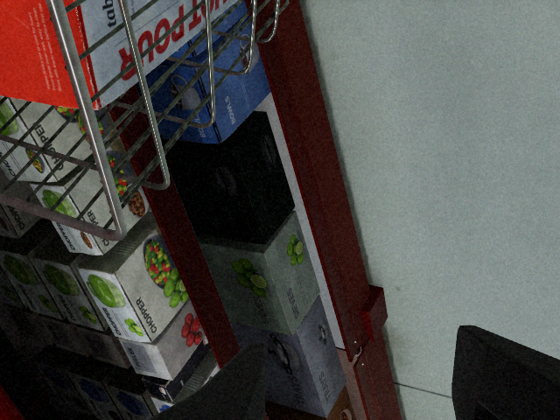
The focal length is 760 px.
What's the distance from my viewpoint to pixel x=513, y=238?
About 132.9 cm from the camera.

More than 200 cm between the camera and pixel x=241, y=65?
no

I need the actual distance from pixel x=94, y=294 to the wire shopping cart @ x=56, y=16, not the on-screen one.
My estimate is 66.2 cm.

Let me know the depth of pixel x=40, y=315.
It's about 110.7 cm away.

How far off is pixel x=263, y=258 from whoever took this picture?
I'd estimate 130.1 cm.

